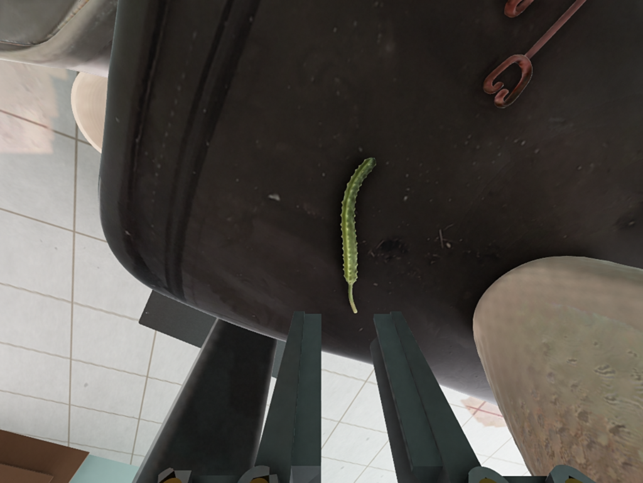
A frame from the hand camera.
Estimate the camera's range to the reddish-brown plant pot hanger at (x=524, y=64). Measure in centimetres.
13.8
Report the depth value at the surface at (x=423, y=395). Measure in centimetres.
8.1
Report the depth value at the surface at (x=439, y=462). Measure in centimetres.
6.6
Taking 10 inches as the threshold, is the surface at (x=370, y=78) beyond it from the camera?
no
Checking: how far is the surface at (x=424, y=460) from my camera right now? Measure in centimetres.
6.6
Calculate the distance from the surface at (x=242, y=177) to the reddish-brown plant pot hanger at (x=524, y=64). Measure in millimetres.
168
